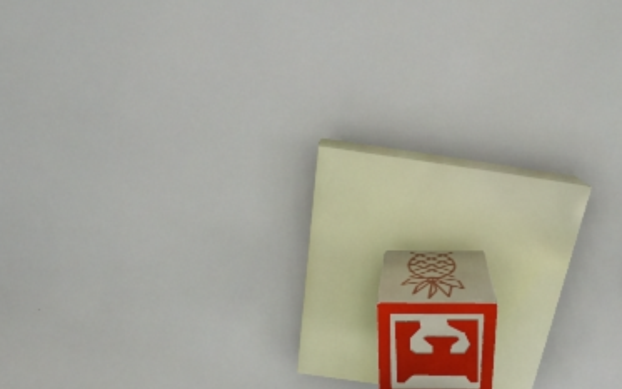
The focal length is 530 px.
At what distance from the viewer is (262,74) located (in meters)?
0.157

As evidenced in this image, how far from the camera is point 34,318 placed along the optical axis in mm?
203

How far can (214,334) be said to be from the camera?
0.630 ft

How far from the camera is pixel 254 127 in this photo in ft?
0.533

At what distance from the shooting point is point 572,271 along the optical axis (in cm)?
15.8

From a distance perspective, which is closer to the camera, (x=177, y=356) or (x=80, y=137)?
(x=80, y=137)

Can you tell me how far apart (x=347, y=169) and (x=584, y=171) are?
0.070 meters

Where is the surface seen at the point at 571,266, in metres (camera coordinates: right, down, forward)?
(0.083, 0.023, 0.157)

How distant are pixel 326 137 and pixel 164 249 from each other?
65 millimetres

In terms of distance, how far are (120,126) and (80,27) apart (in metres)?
0.027

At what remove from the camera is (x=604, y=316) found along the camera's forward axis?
161mm

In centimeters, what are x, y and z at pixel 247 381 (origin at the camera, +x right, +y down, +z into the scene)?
(-2.1, 6.7, 19.7)

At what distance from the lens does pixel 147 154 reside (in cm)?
17.2

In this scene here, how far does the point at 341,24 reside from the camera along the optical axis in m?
0.147

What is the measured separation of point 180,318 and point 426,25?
0.408 ft
